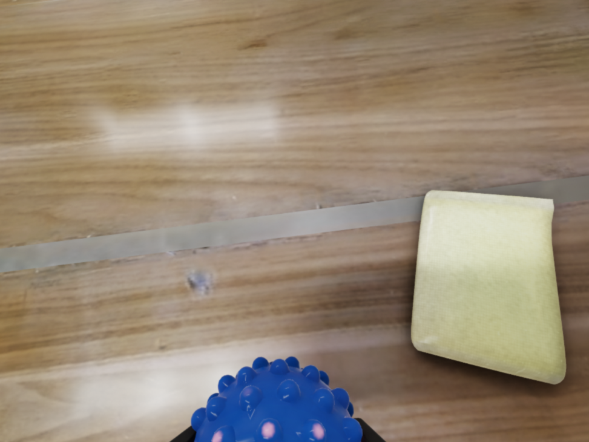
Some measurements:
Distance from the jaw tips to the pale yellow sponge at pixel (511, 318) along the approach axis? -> Roughly 5 centimeters
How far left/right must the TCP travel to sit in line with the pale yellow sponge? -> Right by 13 centimeters
